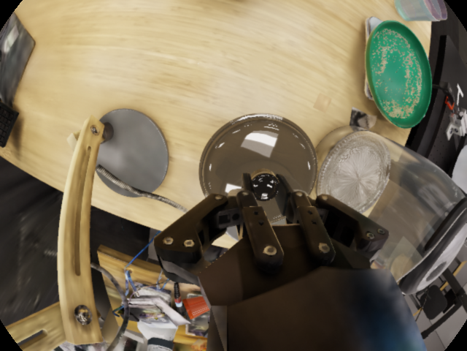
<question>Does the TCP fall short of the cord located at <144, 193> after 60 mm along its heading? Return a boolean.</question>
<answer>False</answer>
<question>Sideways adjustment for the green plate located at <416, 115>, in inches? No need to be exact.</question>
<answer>Right by 12 in</answer>
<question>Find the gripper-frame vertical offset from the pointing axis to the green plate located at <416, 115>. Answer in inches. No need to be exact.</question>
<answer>Up by 4 in</answer>
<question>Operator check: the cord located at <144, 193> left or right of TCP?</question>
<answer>Left</answer>
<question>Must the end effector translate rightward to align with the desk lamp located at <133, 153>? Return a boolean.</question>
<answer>False</answer>
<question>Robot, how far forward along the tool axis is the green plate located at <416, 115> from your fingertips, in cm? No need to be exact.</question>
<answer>Approx. 9 cm</answer>
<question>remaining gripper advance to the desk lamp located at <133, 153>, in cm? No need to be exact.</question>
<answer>Approx. 10 cm</answer>
